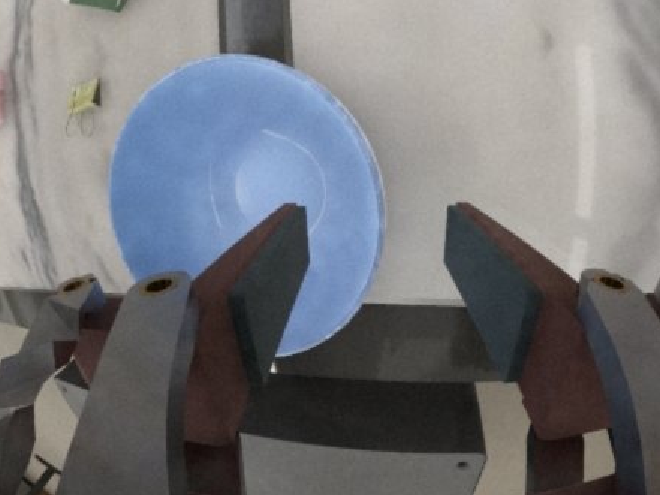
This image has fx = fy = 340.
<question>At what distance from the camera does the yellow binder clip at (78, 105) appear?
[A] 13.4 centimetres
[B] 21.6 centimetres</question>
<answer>B</answer>
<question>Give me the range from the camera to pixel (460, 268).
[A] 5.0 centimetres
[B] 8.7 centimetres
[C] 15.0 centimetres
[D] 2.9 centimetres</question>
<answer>B</answer>
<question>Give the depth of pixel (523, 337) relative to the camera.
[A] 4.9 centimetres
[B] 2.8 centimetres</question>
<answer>A</answer>
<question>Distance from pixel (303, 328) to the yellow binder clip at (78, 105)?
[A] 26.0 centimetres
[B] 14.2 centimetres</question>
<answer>A</answer>
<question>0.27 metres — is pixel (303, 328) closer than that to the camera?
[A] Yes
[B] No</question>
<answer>A</answer>
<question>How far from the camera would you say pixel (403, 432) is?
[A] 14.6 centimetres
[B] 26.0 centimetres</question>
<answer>B</answer>
